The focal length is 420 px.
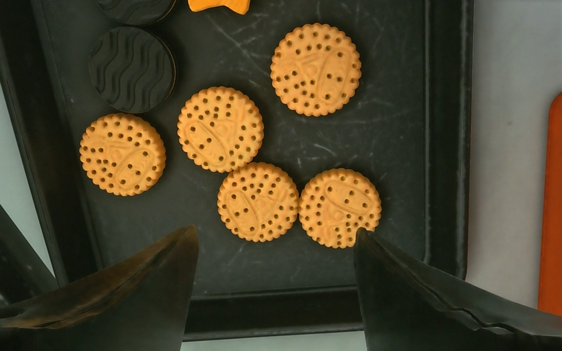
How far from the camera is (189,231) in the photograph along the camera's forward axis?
127mm

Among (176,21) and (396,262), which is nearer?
(396,262)

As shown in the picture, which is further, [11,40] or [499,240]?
[499,240]

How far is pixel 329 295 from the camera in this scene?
27.1 cm

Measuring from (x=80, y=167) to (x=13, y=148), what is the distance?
0.139 feet

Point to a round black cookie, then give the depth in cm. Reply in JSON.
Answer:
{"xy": [121, 65], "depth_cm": 22.6}

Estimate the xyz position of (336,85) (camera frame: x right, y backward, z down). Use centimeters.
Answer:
(2.9, -22.5, -4.8)

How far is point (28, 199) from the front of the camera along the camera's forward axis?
0.27m

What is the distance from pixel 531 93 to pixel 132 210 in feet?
0.80

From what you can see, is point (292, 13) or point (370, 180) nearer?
point (292, 13)

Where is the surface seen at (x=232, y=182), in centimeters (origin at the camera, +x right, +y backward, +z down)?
(-2.8, -24.4, 0.4)

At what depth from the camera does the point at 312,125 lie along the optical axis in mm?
244

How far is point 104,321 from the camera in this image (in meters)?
0.07

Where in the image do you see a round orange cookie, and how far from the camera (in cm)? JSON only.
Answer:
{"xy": [114, 161], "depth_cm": 24.3}

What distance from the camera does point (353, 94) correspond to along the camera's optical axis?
22.8 cm

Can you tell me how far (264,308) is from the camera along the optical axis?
10.58 inches

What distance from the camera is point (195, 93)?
242mm

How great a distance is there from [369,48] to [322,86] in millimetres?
34

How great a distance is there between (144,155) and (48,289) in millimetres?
147
